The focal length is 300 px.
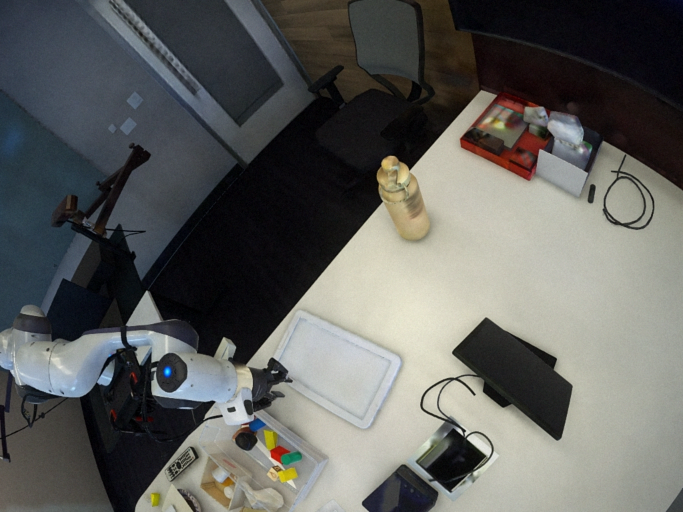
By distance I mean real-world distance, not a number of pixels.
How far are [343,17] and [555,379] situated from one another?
1978 mm

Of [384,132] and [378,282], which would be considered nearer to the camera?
[378,282]

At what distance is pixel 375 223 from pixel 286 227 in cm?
128.0

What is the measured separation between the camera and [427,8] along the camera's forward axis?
1.022 metres

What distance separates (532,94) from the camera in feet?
2.543

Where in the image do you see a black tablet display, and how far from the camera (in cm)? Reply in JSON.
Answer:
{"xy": [536, 377], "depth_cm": 46.1}

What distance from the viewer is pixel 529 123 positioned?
2.549ft

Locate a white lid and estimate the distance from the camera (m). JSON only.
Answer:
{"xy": [343, 370], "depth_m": 0.724}

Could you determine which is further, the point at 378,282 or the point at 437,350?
the point at 378,282

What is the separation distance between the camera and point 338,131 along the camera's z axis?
1494mm

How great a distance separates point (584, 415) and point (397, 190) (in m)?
0.663

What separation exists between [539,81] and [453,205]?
0.525 metres

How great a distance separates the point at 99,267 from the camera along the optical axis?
1.105 m

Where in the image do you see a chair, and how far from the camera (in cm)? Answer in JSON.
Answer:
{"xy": [361, 145], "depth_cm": 138.7}

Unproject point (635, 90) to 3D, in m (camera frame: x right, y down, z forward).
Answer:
(0.777, -0.438, 0.447)

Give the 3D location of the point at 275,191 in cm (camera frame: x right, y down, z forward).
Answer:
(-50.9, -49.4, 226.6)

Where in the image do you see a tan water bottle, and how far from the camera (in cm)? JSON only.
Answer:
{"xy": [409, 219], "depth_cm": 70.4}

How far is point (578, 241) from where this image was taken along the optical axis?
1.998 ft

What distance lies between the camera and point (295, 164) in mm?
2310

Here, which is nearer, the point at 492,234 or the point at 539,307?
the point at 539,307

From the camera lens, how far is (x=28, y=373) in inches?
12.83
